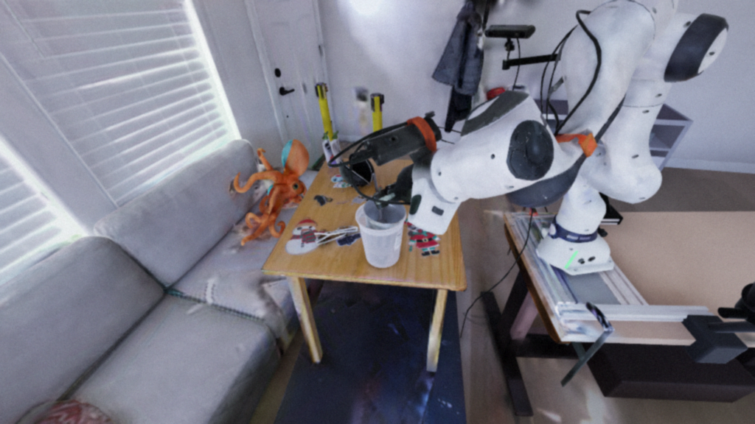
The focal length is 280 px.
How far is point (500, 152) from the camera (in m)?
0.316
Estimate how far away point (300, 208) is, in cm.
91.2
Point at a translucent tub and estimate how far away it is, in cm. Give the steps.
Position in the image: (375, 248)
Endpoints: (360, 233), (401, 240)
Size in pixels = sqrt((401 - 360)**2 + (240 - 233)**2) = 42 px
Physical size ~ 9.8 cm
Distance from the camera = focal length * physical size / size in pixels = 280 * 9.8 / 42 = 65.3 cm
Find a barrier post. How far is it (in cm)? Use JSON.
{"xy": [377, 122], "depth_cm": 183.3}
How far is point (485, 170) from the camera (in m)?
0.333
